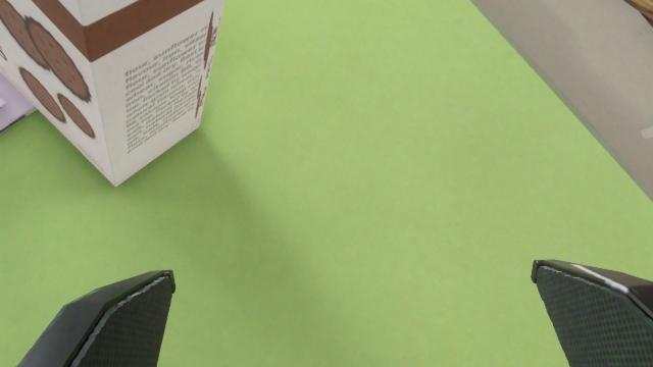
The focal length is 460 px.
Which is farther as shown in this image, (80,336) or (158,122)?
(158,122)

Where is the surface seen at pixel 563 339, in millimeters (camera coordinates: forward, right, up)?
(94, 49, -32)

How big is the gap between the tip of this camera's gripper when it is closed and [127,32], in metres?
0.130

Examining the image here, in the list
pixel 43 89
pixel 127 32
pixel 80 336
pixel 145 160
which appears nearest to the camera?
pixel 80 336

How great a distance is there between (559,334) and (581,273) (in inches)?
0.62

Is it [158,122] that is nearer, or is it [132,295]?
[132,295]

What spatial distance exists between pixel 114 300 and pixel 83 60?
129mm

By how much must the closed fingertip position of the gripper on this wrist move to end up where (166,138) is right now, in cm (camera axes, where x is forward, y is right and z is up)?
(18.3, -10.8, 5.1)

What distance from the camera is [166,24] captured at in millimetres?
189

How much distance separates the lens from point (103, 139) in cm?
23.0

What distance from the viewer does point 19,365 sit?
0.063 m

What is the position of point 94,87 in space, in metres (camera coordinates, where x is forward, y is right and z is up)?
(0.185, -0.094, 0.039)

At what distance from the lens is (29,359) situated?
0.064m

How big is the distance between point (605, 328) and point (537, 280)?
25mm

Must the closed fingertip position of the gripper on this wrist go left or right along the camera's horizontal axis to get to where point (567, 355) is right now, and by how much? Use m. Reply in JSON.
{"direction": "right", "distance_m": 0.042}

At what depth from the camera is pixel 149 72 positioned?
0.209 metres

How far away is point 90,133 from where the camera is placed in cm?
24.0

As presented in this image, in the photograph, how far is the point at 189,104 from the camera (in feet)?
0.903

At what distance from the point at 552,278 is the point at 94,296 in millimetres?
91

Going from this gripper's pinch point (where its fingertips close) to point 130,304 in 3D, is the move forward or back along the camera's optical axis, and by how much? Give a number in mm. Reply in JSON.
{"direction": "back", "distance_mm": 26}

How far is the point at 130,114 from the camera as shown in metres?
0.226

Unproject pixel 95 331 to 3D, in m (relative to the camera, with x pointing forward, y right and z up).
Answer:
(0.070, -0.035, -0.023)

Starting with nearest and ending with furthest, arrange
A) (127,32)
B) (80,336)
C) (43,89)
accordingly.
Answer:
(80,336)
(127,32)
(43,89)

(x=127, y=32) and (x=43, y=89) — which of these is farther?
(x=43, y=89)

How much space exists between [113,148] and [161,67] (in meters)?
0.058

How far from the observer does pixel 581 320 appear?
0.287 ft
